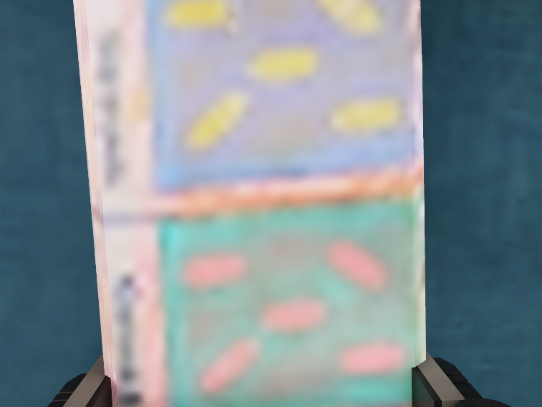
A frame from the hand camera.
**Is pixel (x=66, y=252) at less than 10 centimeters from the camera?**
No.

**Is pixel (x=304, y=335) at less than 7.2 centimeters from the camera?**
No.

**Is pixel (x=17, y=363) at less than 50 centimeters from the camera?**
Yes.

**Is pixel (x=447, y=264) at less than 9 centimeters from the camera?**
No.

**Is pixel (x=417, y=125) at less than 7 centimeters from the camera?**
No.

